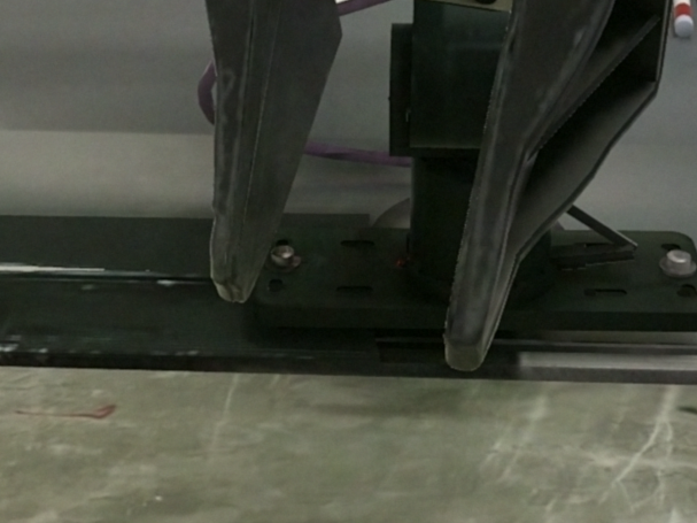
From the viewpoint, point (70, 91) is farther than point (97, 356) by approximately 24.4 centimeters.
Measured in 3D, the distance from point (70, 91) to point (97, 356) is 29.2 centimeters.
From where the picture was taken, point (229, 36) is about 24.6 centimeters away.
